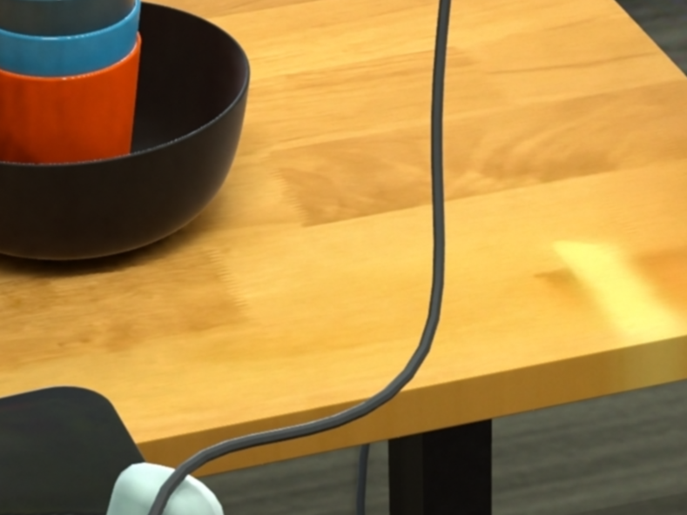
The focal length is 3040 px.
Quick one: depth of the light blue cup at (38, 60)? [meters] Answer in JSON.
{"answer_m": 1.35}
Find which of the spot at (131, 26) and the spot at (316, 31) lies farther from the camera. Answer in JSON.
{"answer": "spot at (316, 31)"}
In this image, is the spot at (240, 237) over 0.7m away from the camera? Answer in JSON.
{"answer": true}
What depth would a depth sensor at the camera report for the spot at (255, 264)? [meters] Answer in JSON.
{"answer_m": 1.38}
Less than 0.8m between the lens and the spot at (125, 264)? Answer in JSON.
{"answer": false}
